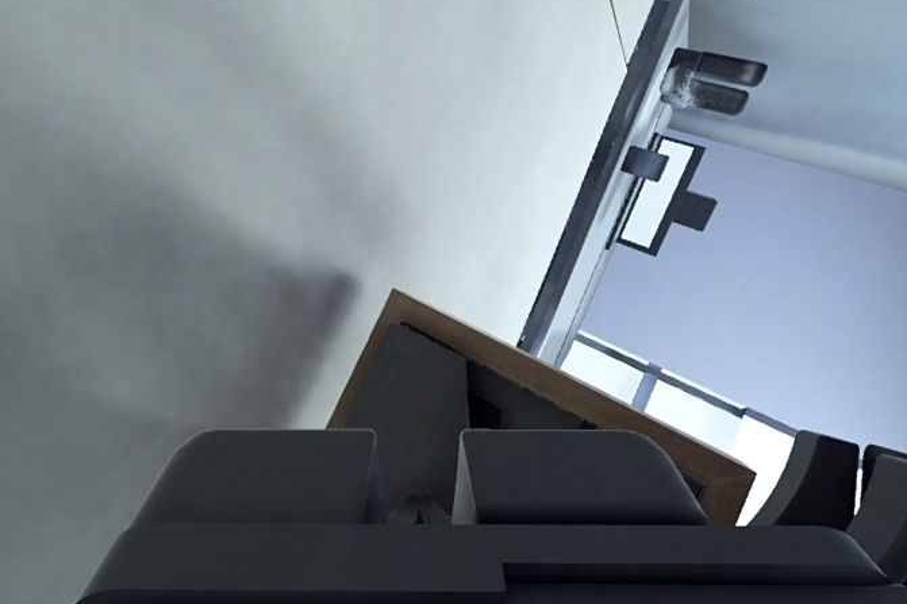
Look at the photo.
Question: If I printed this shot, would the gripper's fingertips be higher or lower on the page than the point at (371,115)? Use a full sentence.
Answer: The gripper's fingertips are lower in the shot.

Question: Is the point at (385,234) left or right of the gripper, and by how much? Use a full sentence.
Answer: The side-to-side move that centers the gripper on the point at (385,234) is 1.4 centimetres to the left.

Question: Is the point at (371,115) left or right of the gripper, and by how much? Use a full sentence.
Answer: The side-to-side move that centers the gripper on the point at (371,115) is 1.7 centimetres to the left.

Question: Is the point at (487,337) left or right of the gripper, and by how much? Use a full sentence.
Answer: The side-to-side move that centers the gripper on the point at (487,337) is 2.3 centimetres to the right.

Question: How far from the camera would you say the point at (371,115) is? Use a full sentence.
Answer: The estimated depth of the point at (371,115) from the camera is 16.2 centimetres.

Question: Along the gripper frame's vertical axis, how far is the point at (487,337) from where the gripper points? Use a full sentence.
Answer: In the gripper frame, the vertical correction needed to align with the point at (487,337) is 4.0 centimetres up.

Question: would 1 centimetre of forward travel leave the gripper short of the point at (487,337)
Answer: Yes

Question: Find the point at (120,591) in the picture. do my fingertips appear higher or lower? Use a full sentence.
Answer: The fingertips are higher in the picture.

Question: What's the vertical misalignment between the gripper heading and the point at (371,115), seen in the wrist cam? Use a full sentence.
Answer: To line the gripper up with the point at (371,115) in its own frame, it must move 10.9 centimetres up.

